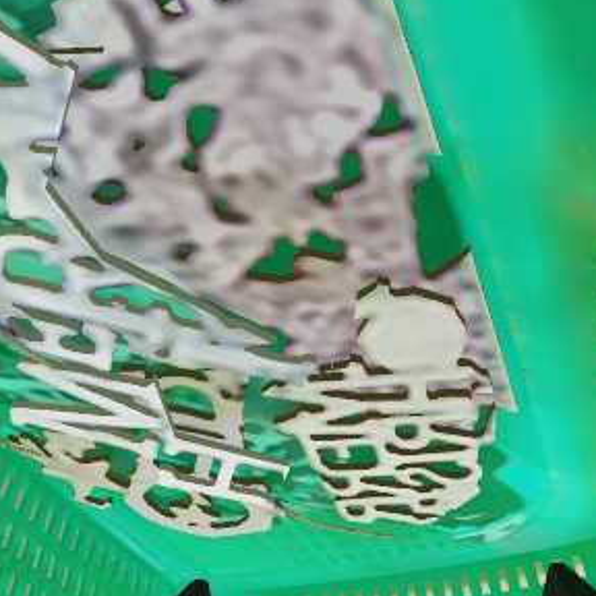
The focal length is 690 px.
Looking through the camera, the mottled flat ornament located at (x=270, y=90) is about eleven centimetres away.
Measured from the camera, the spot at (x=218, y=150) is twelve centimetres away.
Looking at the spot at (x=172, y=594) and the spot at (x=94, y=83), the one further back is the spot at (x=172, y=594).
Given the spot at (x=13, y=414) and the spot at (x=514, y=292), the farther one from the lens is the spot at (x=13, y=414).
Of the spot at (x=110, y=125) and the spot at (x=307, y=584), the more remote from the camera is the spot at (x=307, y=584).
